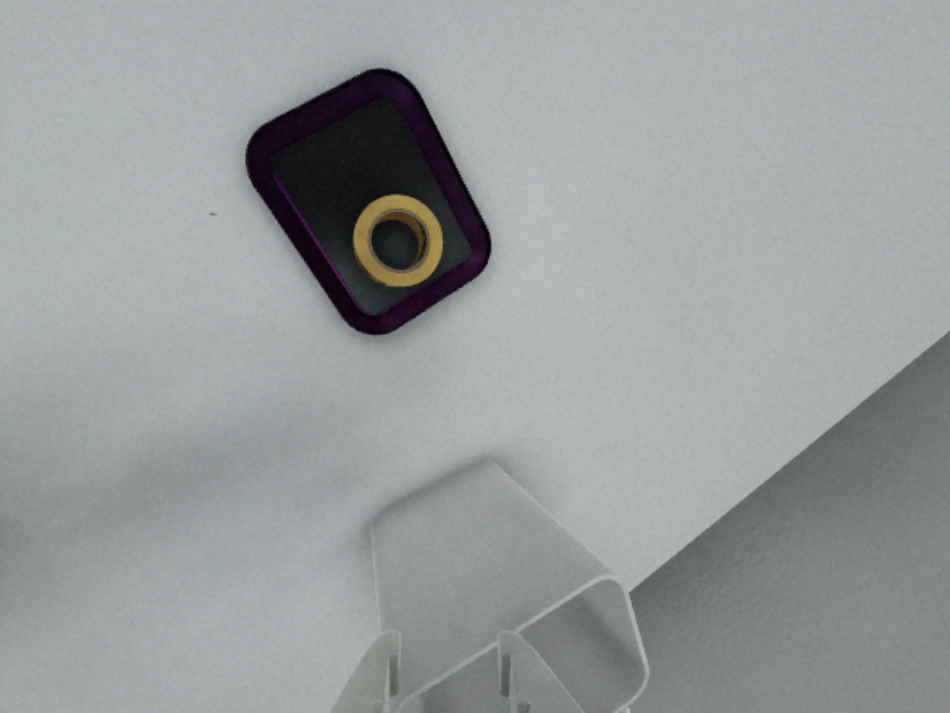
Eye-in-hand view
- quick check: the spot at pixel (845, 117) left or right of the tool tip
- right
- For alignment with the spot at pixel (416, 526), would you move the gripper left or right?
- left
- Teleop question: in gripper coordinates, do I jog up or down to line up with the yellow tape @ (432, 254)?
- up
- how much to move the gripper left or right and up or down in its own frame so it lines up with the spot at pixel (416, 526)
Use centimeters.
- 1.5 centimeters to the left, 4.1 centimeters down
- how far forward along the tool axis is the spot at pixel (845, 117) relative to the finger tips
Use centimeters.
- roughly 20.9 centimeters
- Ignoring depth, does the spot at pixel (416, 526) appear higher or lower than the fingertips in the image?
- higher
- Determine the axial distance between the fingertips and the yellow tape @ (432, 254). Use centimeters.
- roughly 10.5 centimeters
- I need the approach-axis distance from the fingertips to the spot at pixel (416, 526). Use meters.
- roughly 0.095 meters
